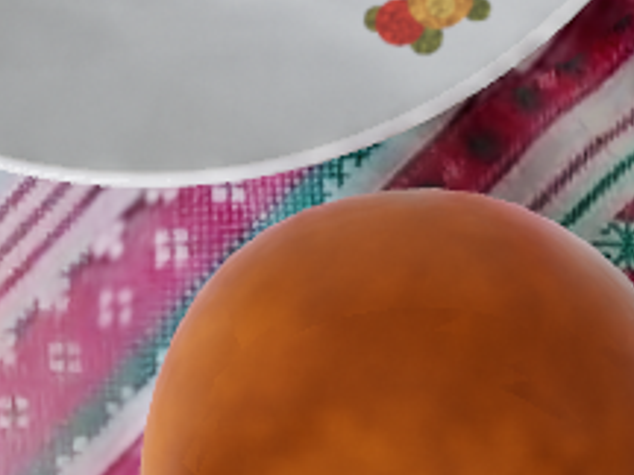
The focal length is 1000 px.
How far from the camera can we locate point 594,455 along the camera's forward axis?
10.8cm

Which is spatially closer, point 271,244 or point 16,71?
point 271,244

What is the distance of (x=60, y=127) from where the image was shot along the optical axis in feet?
0.505

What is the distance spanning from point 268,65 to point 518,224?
52 mm

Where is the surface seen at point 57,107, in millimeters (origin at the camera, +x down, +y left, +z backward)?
(-20, 39, -157)

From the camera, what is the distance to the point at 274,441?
0.111 m

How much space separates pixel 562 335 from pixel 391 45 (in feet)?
0.193

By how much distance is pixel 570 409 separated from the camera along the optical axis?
109mm

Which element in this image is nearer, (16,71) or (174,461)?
(174,461)

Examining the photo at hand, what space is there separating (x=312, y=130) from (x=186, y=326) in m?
0.035

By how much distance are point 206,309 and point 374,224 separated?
2.4cm

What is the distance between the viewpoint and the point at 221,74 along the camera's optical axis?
0.159 m

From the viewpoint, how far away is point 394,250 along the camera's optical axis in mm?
121

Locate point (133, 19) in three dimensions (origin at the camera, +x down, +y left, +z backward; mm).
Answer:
(-36, 29, -167)

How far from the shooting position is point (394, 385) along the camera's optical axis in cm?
10.9

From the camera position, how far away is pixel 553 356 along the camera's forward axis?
112mm
